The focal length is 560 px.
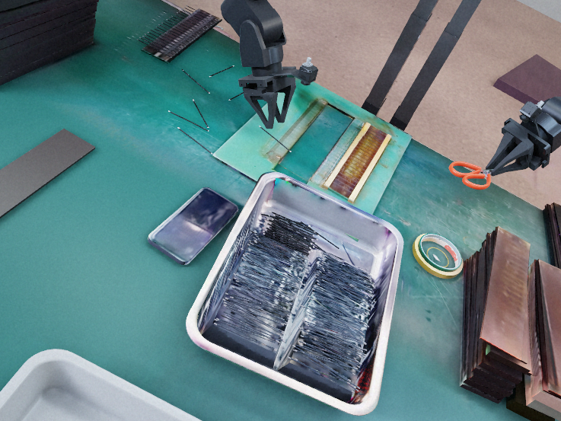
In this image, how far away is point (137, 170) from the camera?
2.990ft

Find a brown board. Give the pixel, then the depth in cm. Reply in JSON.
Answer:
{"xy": [496, 316], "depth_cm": 82.4}

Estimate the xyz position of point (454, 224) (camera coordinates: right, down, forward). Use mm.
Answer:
(339, 28, 1088)

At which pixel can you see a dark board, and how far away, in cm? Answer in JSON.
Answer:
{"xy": [38, 160], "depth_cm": 85.1}

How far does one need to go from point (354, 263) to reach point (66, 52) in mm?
669

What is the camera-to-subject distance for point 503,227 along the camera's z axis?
1137 millimetres

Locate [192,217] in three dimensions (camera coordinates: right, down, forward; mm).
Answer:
(-137, 11, 867)

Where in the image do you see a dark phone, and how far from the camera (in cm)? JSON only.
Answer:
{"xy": [195, 216], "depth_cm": 86.9}

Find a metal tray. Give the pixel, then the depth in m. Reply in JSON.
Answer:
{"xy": [309, 202], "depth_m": 0.951}

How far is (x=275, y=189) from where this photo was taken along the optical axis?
0.950 metres

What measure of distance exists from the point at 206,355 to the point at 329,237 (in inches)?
12.64

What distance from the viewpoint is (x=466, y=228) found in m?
1.093

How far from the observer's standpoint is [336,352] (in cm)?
74.7

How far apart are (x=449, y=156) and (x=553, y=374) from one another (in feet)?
6.780

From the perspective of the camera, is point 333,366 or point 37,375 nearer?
point 37,375

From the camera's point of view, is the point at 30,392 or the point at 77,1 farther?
the point at 77,1

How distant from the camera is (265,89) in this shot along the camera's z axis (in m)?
1.012

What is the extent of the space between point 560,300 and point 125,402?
700mm

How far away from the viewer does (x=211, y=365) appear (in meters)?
0.718

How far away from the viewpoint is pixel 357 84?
294.9 cm

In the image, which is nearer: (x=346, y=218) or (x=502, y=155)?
(x=346, y=218)
